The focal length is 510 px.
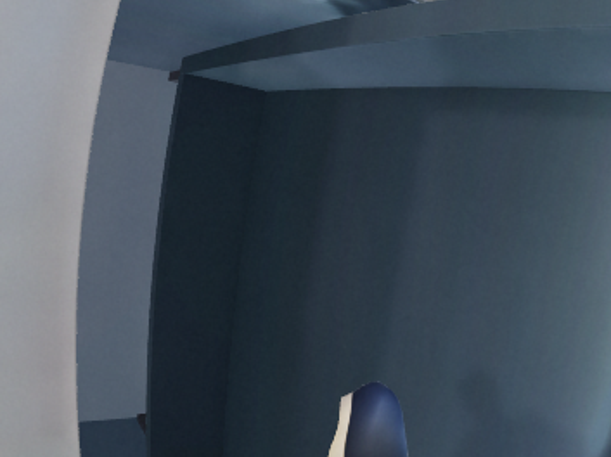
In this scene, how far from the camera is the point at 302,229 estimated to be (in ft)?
1.458

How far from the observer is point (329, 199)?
413mm

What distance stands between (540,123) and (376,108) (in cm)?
14.3

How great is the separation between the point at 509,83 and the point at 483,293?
4.84 inches

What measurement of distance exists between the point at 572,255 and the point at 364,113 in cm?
20.1

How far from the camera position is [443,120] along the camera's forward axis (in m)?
0.314

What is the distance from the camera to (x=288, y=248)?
0.462 meters

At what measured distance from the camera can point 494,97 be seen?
0.281 m

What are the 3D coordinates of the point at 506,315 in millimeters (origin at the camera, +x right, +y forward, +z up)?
(112, 268, -51)

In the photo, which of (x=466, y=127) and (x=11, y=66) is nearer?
(x=11, y=66)

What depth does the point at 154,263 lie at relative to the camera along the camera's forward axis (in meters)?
0.499

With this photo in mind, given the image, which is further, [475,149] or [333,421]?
[333,421]

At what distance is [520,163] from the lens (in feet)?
0.869

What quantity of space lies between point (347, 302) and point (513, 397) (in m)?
0.158

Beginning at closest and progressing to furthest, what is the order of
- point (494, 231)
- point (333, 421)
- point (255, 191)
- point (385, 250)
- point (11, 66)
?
point (11, 66) < point (494, 231) < point (385, 250) < point (333, 421) < point (255, 191)

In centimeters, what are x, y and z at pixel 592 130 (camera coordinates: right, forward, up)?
(14.6, 22.7, 5.0)

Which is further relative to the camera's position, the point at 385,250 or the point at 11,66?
the point at 385,250

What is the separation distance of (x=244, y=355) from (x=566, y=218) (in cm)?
37.7

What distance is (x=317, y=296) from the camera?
1.380 feet

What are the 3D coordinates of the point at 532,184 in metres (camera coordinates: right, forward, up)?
(0.124, 0.258, 0.024)

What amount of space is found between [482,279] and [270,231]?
0.815 ft

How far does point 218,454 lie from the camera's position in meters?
0.572

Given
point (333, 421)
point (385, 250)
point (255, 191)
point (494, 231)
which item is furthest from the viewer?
point (255, 191)
